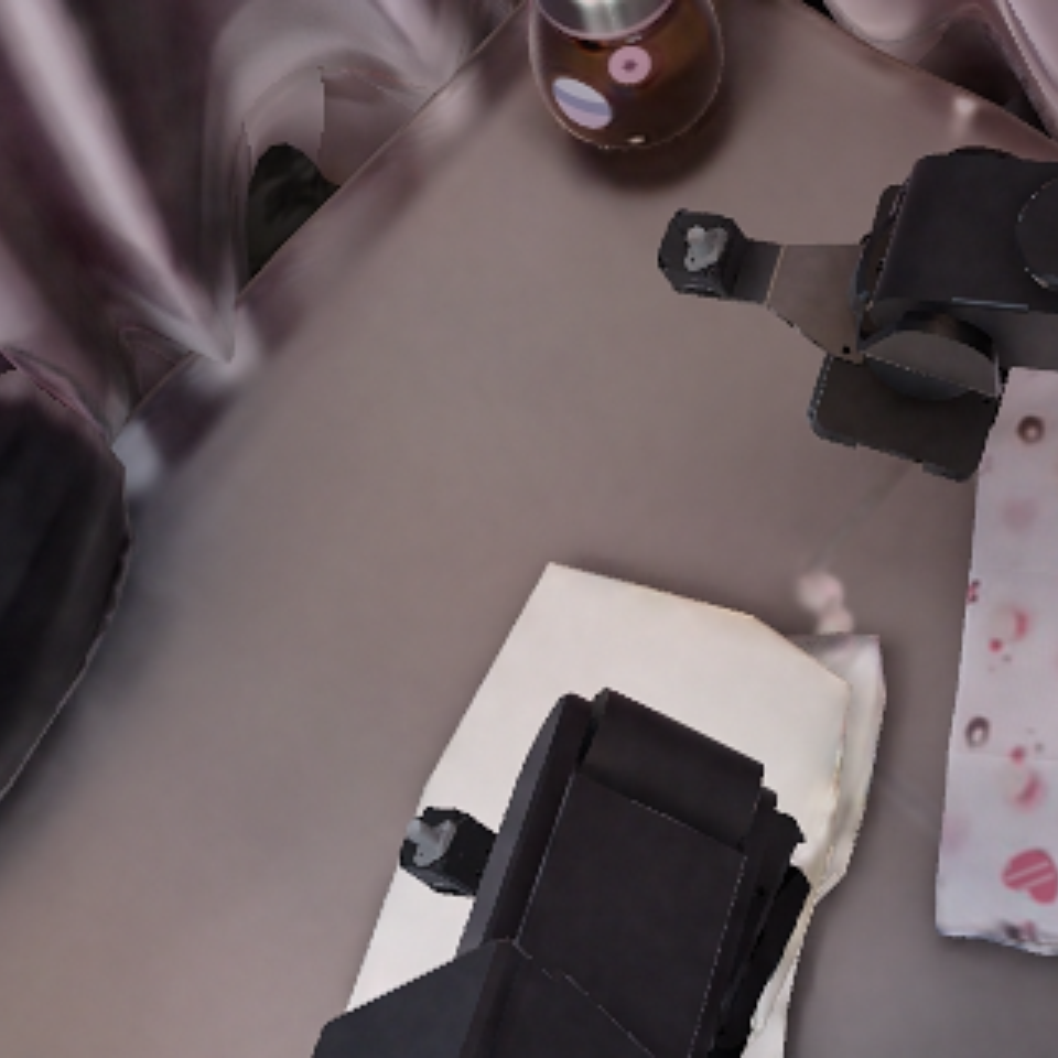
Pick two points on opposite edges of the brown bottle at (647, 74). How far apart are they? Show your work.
True size: about 8.1 cm
Opposite edges: (535, 74), (719, 74)
Size in pixels = 719 - 535 = 184 px
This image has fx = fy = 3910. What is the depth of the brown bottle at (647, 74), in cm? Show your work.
Distance = focal length * true size / size in pixels = 3910 * 8.1 / 184 = 172.1 cm
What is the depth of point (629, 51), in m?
1.666
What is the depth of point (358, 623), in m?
1.659
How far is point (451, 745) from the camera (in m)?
1.616
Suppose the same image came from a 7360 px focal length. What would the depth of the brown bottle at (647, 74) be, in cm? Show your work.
Distance = focal length * true size / size in pixels = 7360 * 8.1 / 184 = 324.0 cm
